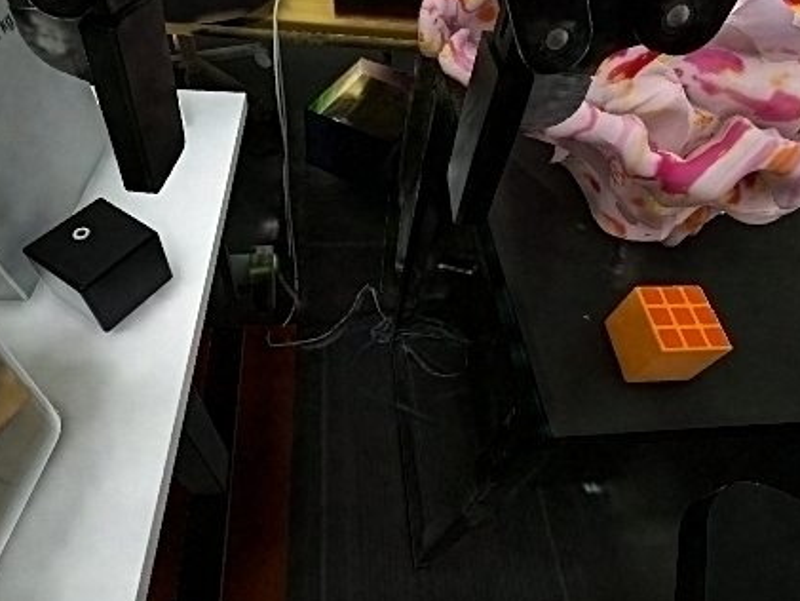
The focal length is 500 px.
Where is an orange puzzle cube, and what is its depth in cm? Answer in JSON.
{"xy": [671, 320], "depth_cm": 35.7}
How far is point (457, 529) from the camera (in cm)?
67.7
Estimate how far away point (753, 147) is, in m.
0.361
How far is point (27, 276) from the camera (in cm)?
44.9
